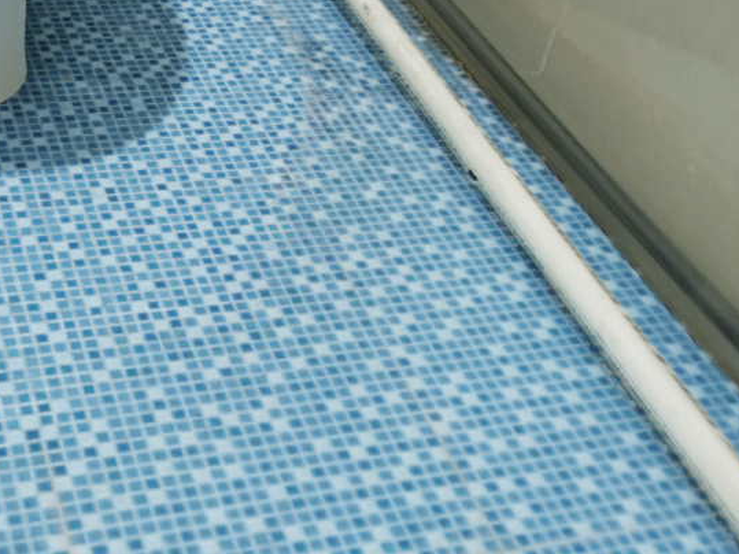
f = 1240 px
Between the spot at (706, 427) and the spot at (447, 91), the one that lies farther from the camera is the spot at (447, 91).
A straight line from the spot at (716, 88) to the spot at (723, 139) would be 0.046 m long.
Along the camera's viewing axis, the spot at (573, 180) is 1.293 m out.
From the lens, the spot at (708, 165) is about 1.190 m away.
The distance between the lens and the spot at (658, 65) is 1.238 m.
